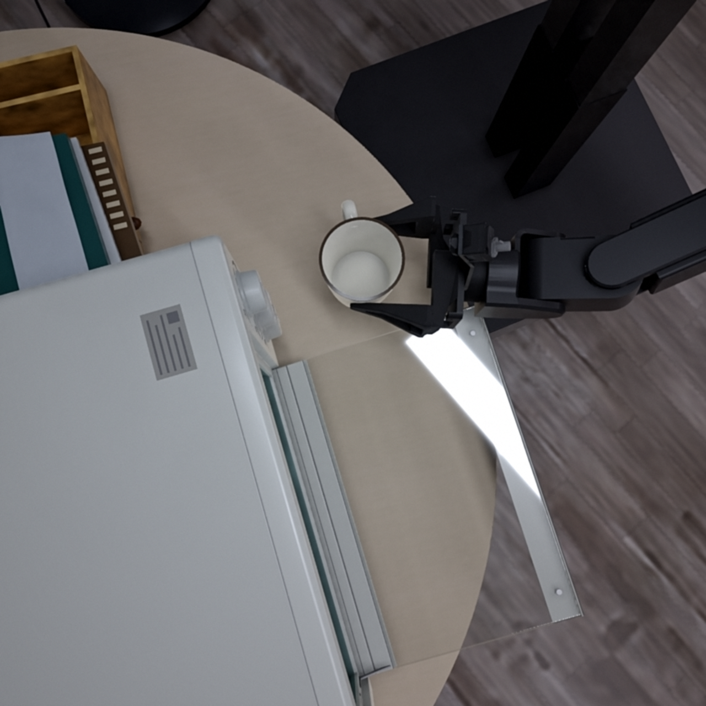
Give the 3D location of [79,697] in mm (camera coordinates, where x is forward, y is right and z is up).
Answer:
(411, -176, -222)

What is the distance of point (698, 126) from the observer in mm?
1573

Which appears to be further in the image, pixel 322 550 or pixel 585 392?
pixel 585 392

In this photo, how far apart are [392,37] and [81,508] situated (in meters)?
1.491

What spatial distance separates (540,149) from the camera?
109.6 centimetres

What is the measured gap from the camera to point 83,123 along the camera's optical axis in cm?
73.0

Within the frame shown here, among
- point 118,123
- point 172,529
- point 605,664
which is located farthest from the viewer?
point 605,664

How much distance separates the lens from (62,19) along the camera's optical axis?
1.578m

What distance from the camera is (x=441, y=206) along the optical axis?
127.6 cm

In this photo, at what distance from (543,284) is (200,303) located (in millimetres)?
307

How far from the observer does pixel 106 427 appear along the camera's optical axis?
1.429ft

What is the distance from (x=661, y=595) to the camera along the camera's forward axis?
141.4 centimetres

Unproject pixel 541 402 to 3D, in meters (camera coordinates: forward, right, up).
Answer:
(1.469, 0.434, -0.115)

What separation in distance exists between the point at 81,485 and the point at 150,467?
0.047 meters

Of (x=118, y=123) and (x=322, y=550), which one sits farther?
(x=118, y=123)

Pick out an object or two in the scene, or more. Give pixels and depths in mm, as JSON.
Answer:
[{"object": "green book", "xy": [90, 241], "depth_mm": 610}, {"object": "white mug", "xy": [361, 242], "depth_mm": 636}]

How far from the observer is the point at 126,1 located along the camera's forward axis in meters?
1.539

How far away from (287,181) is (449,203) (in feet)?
1.963
